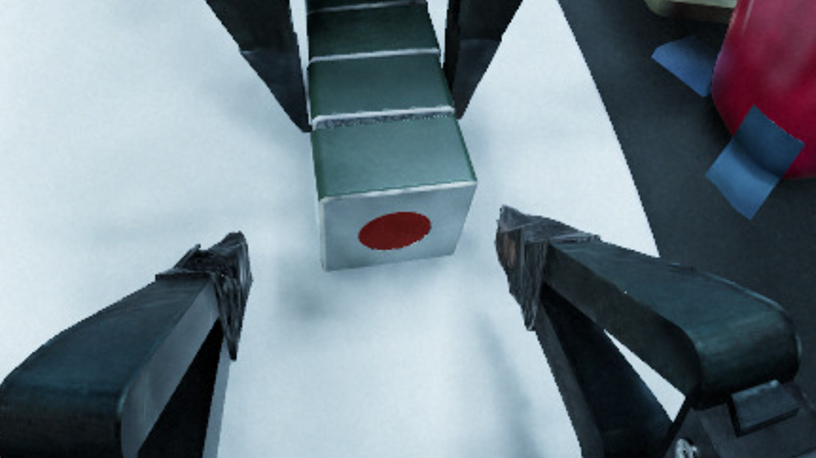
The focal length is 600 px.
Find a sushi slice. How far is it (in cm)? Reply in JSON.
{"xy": [390, 195], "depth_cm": 13.4}
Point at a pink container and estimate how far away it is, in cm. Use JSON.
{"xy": [809, 23], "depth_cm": 13.4}
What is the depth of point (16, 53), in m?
0.22
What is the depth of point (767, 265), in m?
0.16
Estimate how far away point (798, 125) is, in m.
0.16
